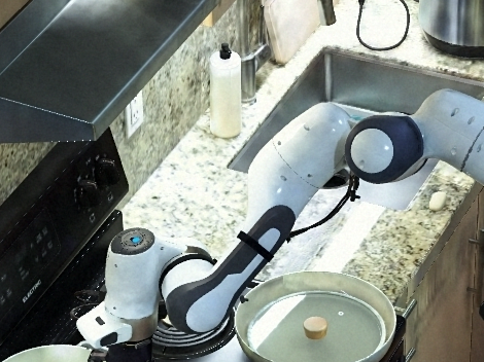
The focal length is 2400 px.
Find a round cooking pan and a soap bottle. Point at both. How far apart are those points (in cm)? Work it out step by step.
Round cooking pan: pixel (248, 311), depth ≈ 434.4 cm
Soap bottle: pixel (232, 121), depth ≈ 493.7 cm
Offset across the image ≈ 39.4 cm
Depth offset = 493.7 - 434.4 = 59.3 cm
Distance = √(offset across the image² + depth offset²) = √(39.4² + 59.3²) = 71.2 cm
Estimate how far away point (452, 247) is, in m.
4.876
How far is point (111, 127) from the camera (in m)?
4.636
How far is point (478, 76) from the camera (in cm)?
511.4
